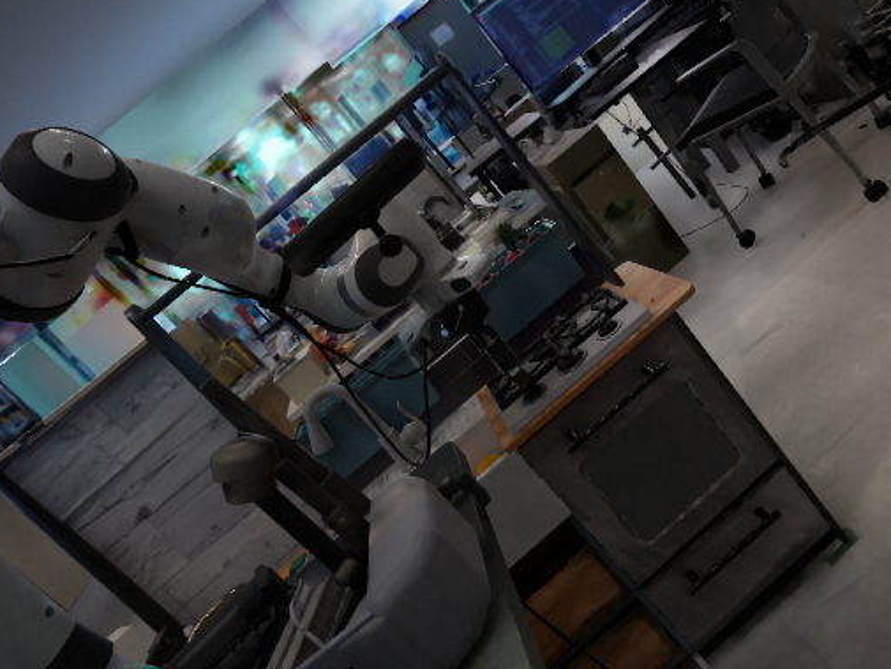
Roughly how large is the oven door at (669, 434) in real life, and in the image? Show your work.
True size ≈ 32.5 cm
Endpoints: (577, 517), (726, 385)
Apparent size = sqrt((726 - 577)^2 + (517 - 385)^2) = 199 px
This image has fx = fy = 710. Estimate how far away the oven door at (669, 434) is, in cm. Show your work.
Depth = focal length * true size / apparent size = 710 * 32.5 / 199 = 116.0 cm
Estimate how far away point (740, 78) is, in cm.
243.4
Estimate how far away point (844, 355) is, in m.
1.669
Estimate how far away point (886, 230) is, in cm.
198.1
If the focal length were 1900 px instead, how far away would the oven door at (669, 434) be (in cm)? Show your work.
Depth = focal length * true size / apparent size = 1900 * 32.5 / 199 = 310.3 cm
